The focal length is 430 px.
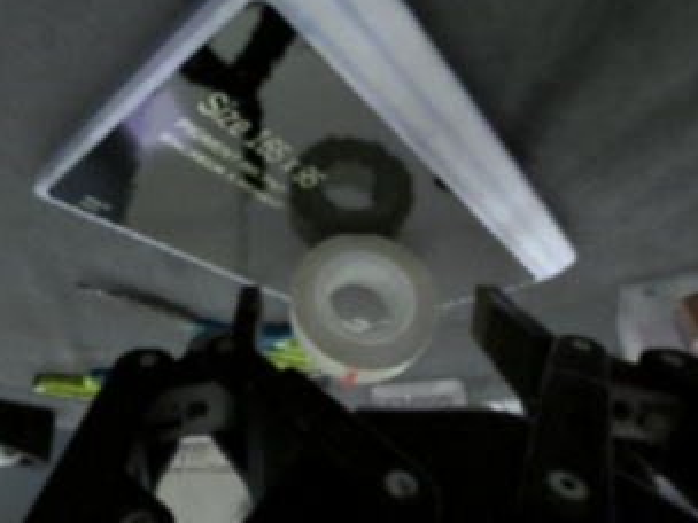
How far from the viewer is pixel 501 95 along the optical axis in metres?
0.137

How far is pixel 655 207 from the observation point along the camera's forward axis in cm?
20.6

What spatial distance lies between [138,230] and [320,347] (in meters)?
0.079

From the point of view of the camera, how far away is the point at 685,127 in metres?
0.161

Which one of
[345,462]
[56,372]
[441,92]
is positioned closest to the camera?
[345,462]

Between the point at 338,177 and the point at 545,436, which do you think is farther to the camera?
the point at 338,177

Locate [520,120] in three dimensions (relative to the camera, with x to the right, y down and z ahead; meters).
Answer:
(0.054, -0.047, 0.148)

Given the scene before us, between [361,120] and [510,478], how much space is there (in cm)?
8.5

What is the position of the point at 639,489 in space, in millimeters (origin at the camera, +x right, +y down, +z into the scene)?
(48, 38, 85)

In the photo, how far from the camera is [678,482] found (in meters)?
0.117

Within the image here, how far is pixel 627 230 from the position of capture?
0.223m

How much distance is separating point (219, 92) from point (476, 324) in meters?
0.121

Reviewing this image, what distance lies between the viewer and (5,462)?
0.470 metres

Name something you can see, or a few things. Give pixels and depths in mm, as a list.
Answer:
- black tape dispenser (5, 423): 460 mm
- tape roll (315, 315): 151 mm

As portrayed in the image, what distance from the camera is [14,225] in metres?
0.169

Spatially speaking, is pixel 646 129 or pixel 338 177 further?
pixel 646 129

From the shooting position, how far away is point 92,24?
9.7 centimetres

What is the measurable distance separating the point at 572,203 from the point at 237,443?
16.6 cm
